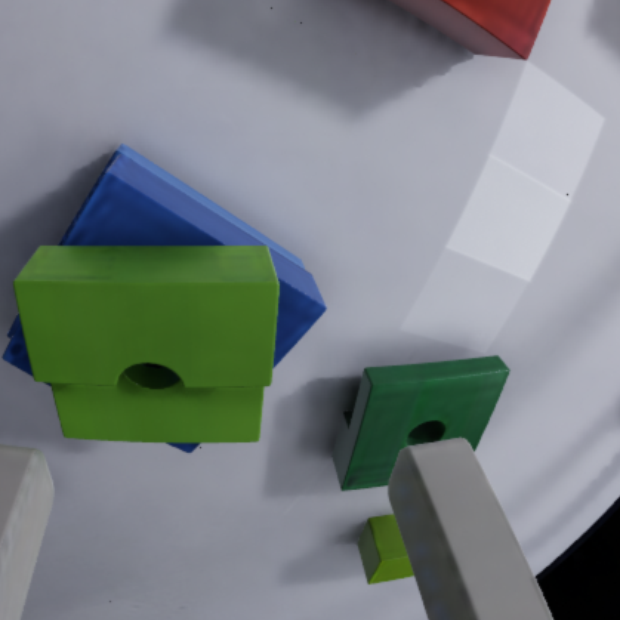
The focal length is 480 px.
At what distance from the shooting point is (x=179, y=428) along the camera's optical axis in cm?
13.3

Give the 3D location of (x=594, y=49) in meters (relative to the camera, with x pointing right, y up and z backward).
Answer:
(0.113, 0.088, -0.141)

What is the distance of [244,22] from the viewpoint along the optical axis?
0.380 ft

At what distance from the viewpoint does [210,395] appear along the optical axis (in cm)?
12.9

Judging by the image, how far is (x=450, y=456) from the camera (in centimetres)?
10.0

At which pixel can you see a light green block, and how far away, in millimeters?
(204, 298), 101 millimeters

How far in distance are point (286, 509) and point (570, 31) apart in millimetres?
240

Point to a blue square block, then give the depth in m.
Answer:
(136, 219), 0.109 m

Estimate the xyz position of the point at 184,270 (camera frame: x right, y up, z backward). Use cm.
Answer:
(-2.8, 0.9, -10.3)

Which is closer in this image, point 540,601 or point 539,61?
point 540,601

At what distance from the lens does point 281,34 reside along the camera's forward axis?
4.71 inches

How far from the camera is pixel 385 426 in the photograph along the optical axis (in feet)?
0.59

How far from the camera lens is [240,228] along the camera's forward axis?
0.14 meters

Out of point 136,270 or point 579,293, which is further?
point 579,293

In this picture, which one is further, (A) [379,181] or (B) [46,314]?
(A) [379,181]

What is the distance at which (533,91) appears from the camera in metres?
0.14

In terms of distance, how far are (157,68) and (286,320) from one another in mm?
80

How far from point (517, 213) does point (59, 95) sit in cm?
16.2

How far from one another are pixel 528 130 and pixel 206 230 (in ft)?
0.39
